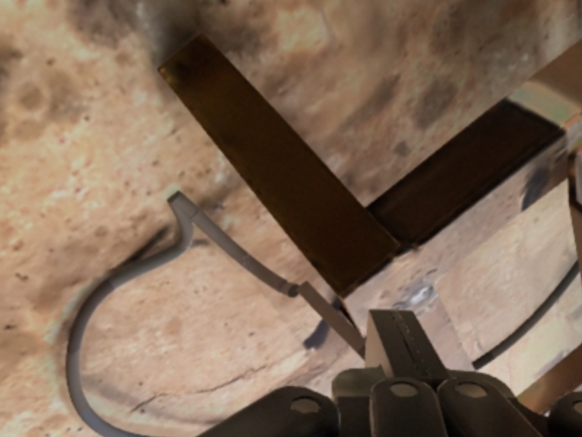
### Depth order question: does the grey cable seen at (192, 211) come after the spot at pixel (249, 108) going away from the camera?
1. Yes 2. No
1

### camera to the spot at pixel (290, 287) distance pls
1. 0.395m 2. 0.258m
1

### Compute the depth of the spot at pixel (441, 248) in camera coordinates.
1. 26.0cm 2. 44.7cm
1

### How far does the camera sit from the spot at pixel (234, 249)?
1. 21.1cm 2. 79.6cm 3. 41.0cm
3

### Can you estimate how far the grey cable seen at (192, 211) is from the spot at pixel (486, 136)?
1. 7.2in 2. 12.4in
1

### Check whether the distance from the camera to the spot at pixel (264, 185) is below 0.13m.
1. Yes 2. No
2

